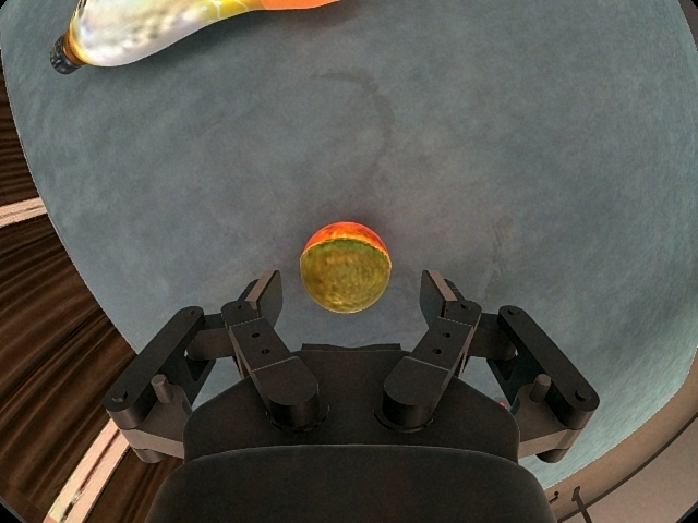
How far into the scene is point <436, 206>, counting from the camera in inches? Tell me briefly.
Depth: 6.8 inches.
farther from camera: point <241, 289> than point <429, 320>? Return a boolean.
true
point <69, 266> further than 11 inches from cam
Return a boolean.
true
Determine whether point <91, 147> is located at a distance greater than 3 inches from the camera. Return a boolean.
true
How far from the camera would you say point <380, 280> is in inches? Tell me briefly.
5.7 inches from the camera.
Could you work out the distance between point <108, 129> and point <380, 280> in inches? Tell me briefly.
Best guess: 8.4 inches.
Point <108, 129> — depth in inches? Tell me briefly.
Looks like 5.8 inches.
